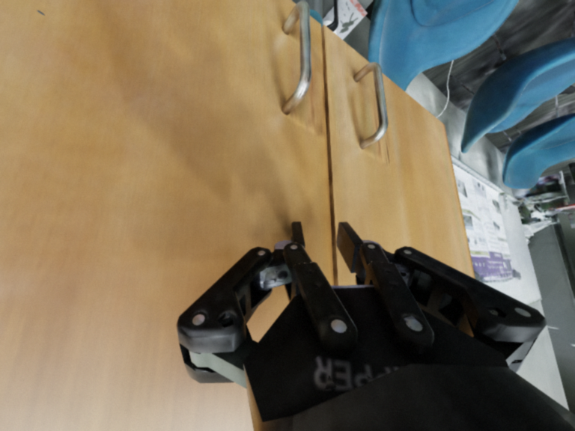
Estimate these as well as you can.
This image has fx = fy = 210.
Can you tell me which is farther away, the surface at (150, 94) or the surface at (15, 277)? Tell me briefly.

The surface at (150, 94), it's more distant.

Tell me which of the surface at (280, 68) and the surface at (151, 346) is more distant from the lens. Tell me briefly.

Looks like the surface at (280, 68).

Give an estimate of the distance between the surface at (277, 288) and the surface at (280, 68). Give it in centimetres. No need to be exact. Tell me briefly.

Best guess: 20 centimeters.

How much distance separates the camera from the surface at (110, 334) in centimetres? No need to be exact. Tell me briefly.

Roughly 10 centimeters.

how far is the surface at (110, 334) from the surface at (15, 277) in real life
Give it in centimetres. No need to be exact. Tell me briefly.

Looks like 5 centimeters.

